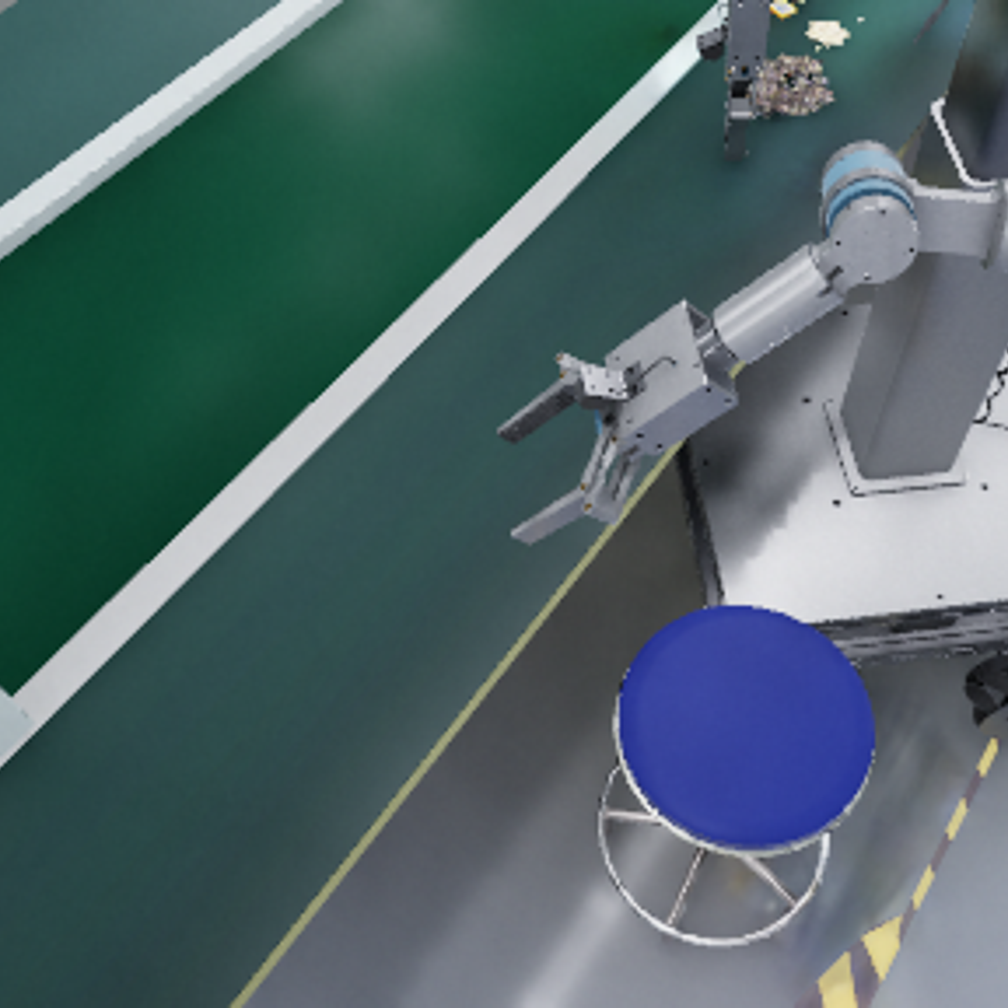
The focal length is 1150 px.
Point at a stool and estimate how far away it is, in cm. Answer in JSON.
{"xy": [782, 764], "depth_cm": 127.6}
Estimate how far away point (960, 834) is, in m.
1.722
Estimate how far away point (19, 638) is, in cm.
107.0
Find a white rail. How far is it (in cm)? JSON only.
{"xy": [103, 628], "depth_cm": 105.4}
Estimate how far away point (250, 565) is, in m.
1.091
